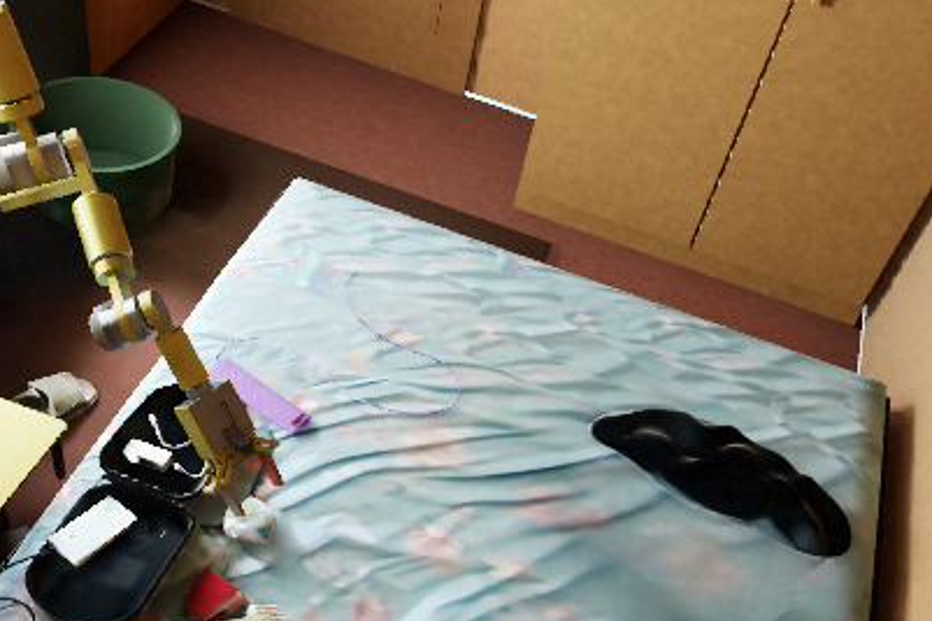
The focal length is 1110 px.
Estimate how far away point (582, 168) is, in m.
3.014
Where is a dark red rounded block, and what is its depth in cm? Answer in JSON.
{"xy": [212, 594], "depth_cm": 172.1}
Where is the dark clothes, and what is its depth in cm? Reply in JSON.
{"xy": [756, 480], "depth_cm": 204.2}
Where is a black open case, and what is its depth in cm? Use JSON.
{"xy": [84, 608], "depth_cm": 166.3}
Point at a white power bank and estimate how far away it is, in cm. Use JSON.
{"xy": [80, 531], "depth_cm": 171.8}
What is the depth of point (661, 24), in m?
2.676
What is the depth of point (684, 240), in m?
3.084
